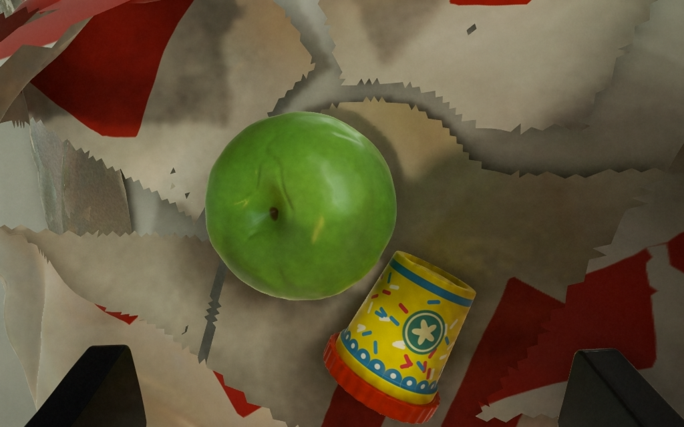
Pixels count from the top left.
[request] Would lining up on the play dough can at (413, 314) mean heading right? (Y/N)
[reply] Y.
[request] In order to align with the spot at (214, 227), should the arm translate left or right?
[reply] Left.
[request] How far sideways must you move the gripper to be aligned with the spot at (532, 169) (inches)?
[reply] Right by 3.2 inches.
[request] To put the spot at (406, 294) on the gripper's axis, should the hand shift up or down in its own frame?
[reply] Down.
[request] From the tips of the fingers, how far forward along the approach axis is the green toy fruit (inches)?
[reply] 2.0 inches.
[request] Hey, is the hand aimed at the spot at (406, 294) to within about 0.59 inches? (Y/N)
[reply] N.
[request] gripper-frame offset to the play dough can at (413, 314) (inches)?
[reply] Right by 1.0 inches, down by 1.1 inches, forward by 2.2 inches.
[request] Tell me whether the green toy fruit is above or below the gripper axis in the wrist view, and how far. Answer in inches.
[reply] Up by 0.5 inches.
